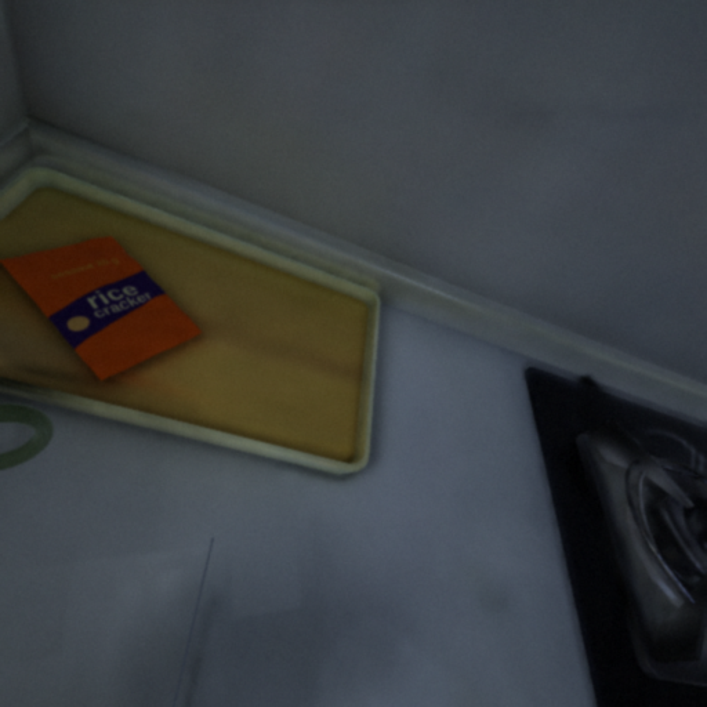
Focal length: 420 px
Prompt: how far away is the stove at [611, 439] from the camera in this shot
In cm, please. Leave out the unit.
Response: 45

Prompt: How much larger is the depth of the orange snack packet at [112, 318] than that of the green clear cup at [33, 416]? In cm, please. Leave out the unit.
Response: 11

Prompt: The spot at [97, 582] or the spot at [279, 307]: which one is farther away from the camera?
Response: spot at [279, 307]

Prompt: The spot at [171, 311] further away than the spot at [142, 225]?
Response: no

